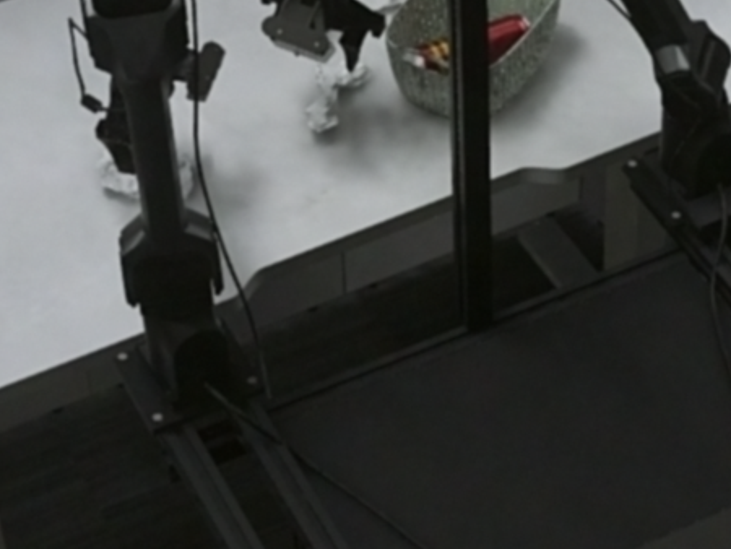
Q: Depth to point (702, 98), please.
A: around 2.58 m
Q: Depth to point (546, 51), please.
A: around 2.88 m
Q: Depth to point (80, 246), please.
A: around 2.72 m
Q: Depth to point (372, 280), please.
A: around 3.68 m
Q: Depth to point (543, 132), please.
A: around 2.82 m
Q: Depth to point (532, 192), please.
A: around 3.73 m
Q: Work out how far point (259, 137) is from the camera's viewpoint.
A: around 2.83 m
